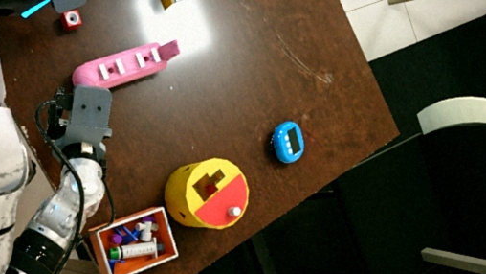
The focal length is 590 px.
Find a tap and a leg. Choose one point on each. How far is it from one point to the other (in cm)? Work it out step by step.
Tap: pixel (146, 230), depth ~ 100.8 cm
Leg: pixel (108, 67), depth ~ 98.3 cm
Difference across the image ~ 28.0 cm
Depth difference = 100.8 - 98.3 = 2.5 cm
Total distance = sqrt(difference across the image**2 + depth difference**2) = sqrt(28.0**2 + 2.5**2) = 28.1 cm
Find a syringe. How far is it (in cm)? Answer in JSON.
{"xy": [140, 248], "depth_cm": 99.9}
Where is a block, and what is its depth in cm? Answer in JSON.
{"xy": [68, 21], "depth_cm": 96.9}
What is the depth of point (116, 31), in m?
1.034
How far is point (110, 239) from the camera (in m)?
0.982
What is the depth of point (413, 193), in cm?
172.0
